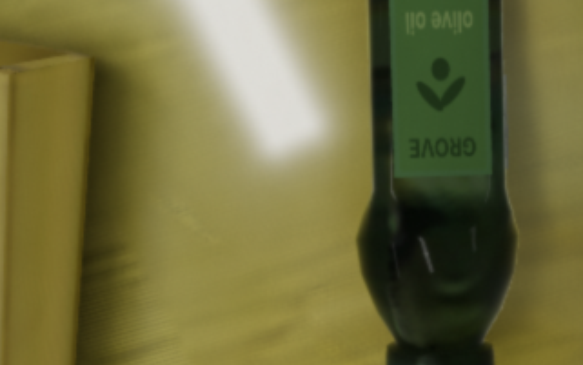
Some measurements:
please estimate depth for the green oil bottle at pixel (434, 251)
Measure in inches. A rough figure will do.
7 inches.
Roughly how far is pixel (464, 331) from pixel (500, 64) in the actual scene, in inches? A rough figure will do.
3 inches.
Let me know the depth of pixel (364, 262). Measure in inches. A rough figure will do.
8 inches.
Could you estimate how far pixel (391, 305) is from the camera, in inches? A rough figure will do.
8 inches.
